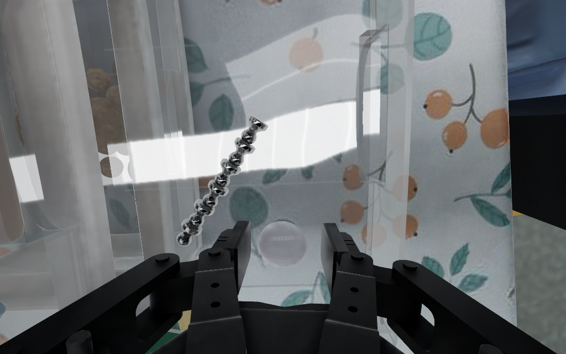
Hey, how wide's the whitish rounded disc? 2.7 centimeters
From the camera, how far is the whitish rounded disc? 15.2 centimeters
